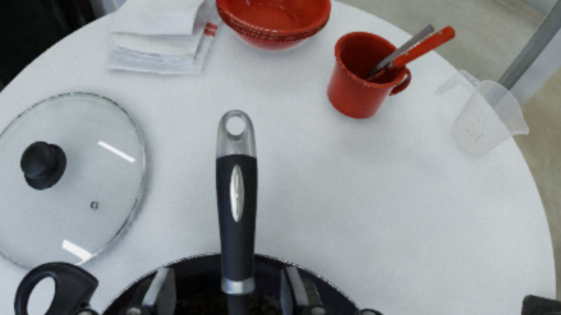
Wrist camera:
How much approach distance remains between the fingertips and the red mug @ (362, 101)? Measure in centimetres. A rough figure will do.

24 centimetres

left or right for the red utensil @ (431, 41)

right

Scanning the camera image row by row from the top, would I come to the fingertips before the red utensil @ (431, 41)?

no

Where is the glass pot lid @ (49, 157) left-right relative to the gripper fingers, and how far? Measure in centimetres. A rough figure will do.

left: 20 centimetres

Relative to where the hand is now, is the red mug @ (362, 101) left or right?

right

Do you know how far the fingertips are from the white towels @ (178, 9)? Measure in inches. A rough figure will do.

16 inches

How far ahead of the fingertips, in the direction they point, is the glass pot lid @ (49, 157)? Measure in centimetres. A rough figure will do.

19 centimetres

